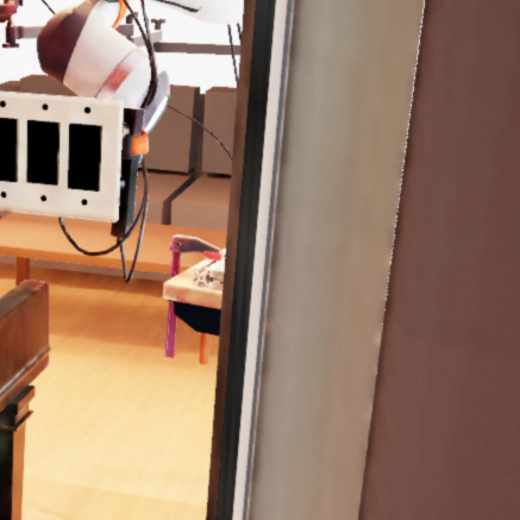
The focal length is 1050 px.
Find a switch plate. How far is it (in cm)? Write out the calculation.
Position in the image: (22, 131)
Endpoints: (36, 214), (45, 94)
Apparent size = sqrt((45 - 36)^2 + (214 - 94)^2) = 120 px
Physical size: about 12.6 cm
Depth = focal length * physical size / apparent size = 1050 * 12.6 / 120 = 110.2 cm
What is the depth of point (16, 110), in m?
1.10
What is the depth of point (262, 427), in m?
1.07
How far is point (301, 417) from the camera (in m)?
1.06
